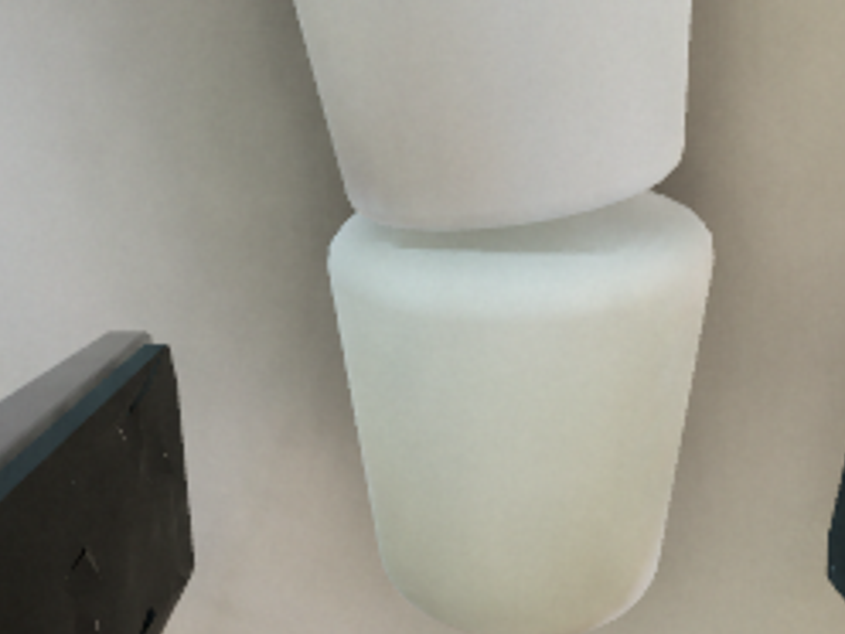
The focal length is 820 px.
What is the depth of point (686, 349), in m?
0.08
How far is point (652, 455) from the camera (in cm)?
8.0
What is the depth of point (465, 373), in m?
0.07
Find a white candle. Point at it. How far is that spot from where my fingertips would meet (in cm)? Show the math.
Where the fingertips would meet: pixel (514, 464), depth ~ 7.8 cm
White candle: pixel (512, 472), depth ~ 7.6 cm
Forward = object depth - fingertip depth = 7.6 - 7.8 = -0.2 cm
Right of the fingertips ~ 0.0 cm
Down from the fingertips ~ 0.1 cm
Total distance = sqrt(forward**2 + right**2 + down**2) = sqrt((-0.2)**2 + 0.0**2 + 0.1**2) = 0.2 cm
